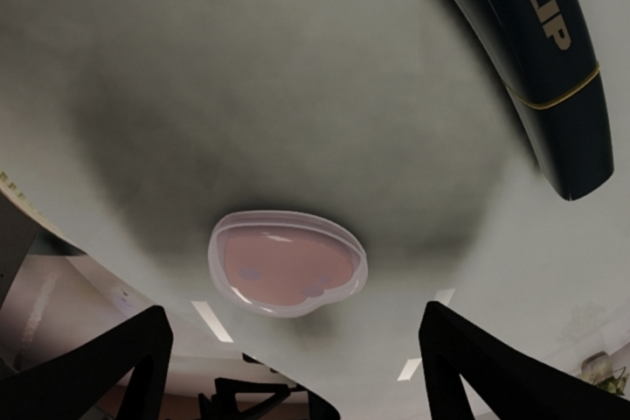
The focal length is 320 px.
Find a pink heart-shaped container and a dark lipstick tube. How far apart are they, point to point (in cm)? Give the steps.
Pink heart-shaped container: pixel (251, 268), depth ≈ 9.7 cm
Dark lipstick tube: pixel (556, 59), depth ≈ 4.2 cm
Offset across the image ≈ 7.7 cm
Depth offset = 9.7 - 4.2 = 5.5 cm
Total distance = sqrt(offset across the image^2 + depth offset^2) = sqrt(7.7^2 + 5.5^2) = 9.5 cm
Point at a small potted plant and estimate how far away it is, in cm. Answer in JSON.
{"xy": [598, 368], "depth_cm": 30.4}
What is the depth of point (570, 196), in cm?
6.8
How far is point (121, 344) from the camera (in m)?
0.061
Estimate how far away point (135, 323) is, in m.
0.070
